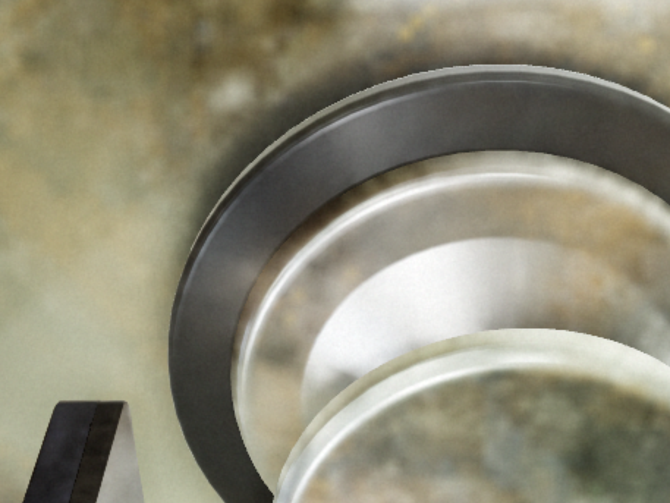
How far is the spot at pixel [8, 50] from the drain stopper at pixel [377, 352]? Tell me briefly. Roughly 5.6 centimeters.
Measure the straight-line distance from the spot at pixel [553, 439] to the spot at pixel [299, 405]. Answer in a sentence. I'd say 4.2 centimeters.
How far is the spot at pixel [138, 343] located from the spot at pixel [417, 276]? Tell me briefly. Estimated: 4.5 centimeters.
